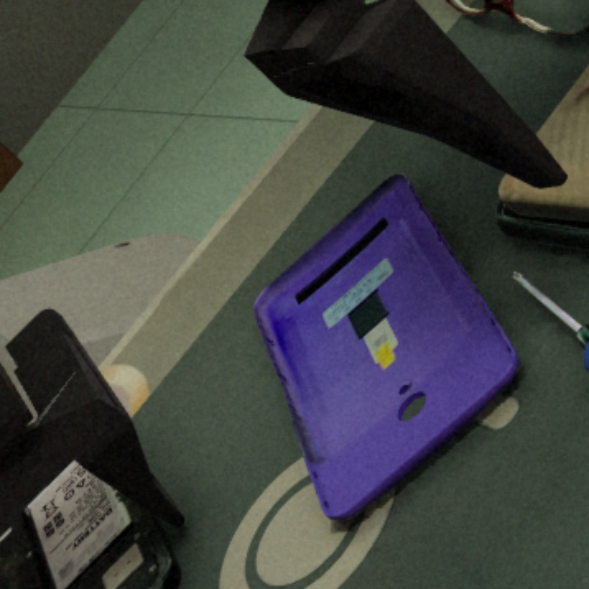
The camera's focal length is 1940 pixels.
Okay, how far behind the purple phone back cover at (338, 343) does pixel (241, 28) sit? How much farther pixel (241, 28) is than the purple phone back cover at (338, 343) from the camera: 189.3 cm.
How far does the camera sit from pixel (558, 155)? The camera is separated from pixel (558, 155) by 59.2 cm.
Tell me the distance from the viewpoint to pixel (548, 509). The estimated depth of pixel (548, 509) from the camera is 51.7 cm.
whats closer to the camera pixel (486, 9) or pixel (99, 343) For pixel (486, 9) versus pixel (99, 343), closer to the camera is pixel (486, 9).
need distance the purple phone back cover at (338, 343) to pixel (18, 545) The vector from the purple phone back cover at (338, 343) to pixel (18, 545) has a length of 14.6 cm.
